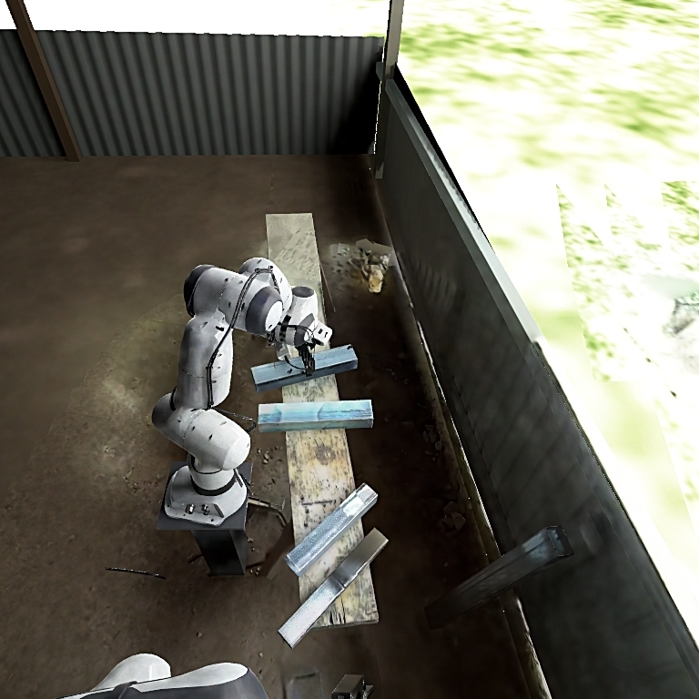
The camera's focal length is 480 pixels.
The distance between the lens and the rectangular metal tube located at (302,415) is 1.52 m.
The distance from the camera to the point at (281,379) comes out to 1.61 m.
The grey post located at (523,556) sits 1.24 m from the camera.
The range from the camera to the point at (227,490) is 1.27 m.
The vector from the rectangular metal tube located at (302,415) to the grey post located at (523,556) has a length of 0.73 m.
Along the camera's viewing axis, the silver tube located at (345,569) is 1.24 m out.
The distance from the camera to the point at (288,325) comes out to 1.36 m.
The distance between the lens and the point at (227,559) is 1.62 m.
